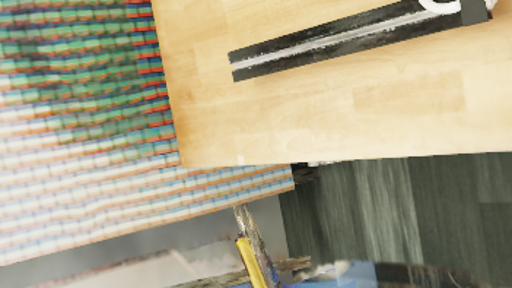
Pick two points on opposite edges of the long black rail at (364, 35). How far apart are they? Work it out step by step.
True size ≈ 6.7 cm
Opposite edges: (359, 13), (368, 49)
Apparent size = √((368 − 359)² + (49 − 13)²) = 37 px
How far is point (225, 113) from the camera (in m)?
1.82
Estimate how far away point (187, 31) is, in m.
1.86
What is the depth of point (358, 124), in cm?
152.1
